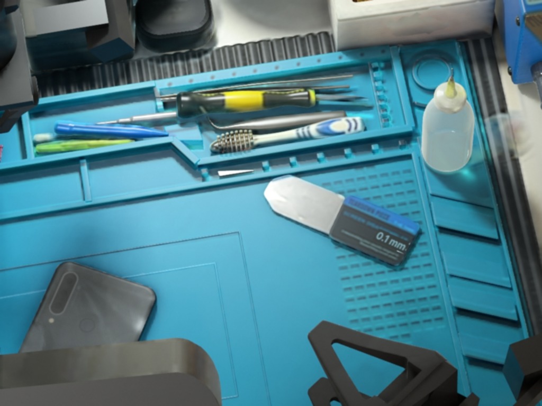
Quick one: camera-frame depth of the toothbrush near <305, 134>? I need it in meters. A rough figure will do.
About 1.6 meters.
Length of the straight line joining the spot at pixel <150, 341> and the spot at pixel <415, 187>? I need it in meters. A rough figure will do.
About 1.0 meters.
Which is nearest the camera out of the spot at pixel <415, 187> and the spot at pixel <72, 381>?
The spot at pixel <72, 381>.
